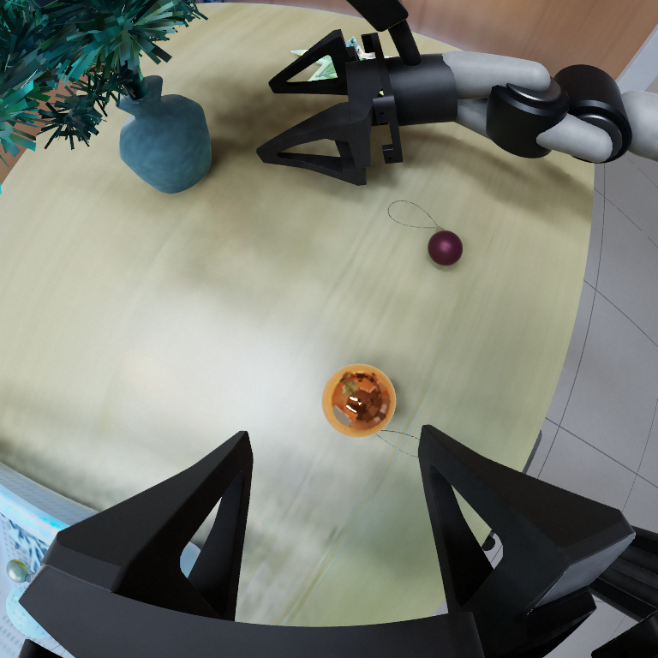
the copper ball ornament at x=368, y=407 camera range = 17.7 centimeters.
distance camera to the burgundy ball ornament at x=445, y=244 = 22.0 centimeters.
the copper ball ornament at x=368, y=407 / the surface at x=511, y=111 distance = 20.6 centimeters.
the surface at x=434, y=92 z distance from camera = 17.3 centimeters.
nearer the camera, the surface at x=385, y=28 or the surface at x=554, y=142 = The surface at x=385, y=28.
